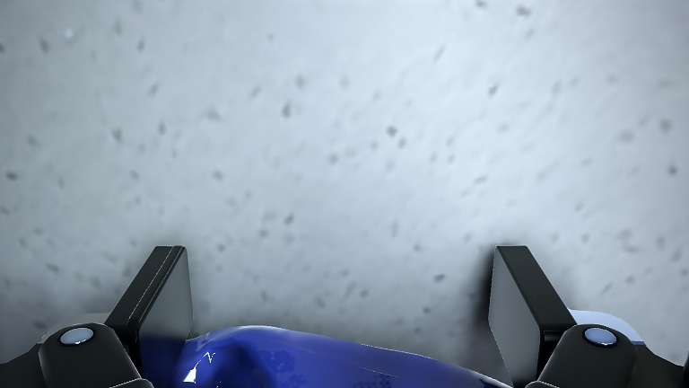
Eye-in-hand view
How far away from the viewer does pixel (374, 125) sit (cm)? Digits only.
13.8
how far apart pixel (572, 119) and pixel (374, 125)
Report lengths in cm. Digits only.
4.4
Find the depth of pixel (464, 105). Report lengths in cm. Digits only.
13.6
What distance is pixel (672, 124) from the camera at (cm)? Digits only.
13.9
